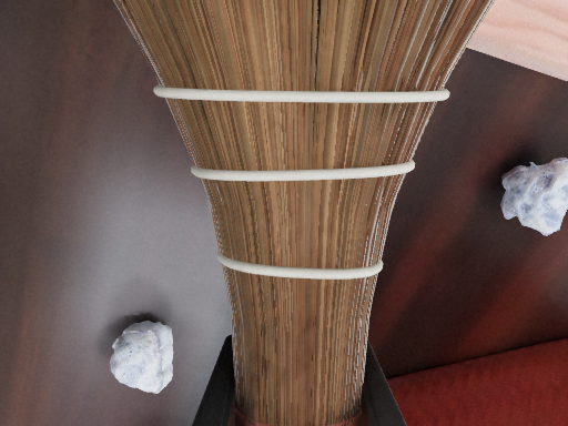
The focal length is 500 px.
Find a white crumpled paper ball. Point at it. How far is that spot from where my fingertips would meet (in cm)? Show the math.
Where the fingertips would meet: pixel (300, 354), depth ≈ 10.9 cm
White crumpled paper ball: pixel (545, 190), depth ≈ 29.1 cm
Ahead = object depth - fingertip depth = 29.1 - 10.9 = 18.2 cm
Right of the fingertips ≈ 14.9 cm
Down from the fingertips ≈ -4.4 cm
Straight-line distance = √(ahead² + right² + down²) = √(18.2² + 14.9² + (-4.4)²) = 23.9 cm
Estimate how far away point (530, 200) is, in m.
0.296
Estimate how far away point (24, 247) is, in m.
0.270
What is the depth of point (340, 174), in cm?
7.8
